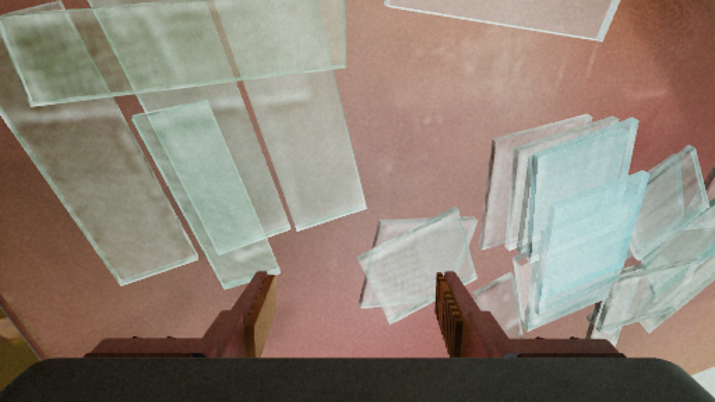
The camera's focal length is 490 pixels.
For alignment with the clear rectangular plate located at (497, 177), would you move the gripper left or right?
right

In the end effector's frame, what displacement reaches the long acrylic plate located at (229, 237)? [cm]
4.9 centimetres left; 1.6 centimetres up; 1.4 centimetres forward

How far is the clear square located at (404, 271) beyond where the jaws currently end, along the gripper axis? [cm]
4.7 centimetres

If we only count the gripper's forward direction, how far is the clear rectangular plate located at (497, 177) from the fingertips? [cm]
5.1 centimetres

Give the horizontal offset in the image from the fingertips to the clear square located at (404, 271). [cm]
2.2 centimetres right

how far forward must the claw go to be level with the point at (187, 226)
[cm]
1.6 centimetres

How far must the fingertips go to be at the point at (451, 127)? [cm]
7.9 centimetres

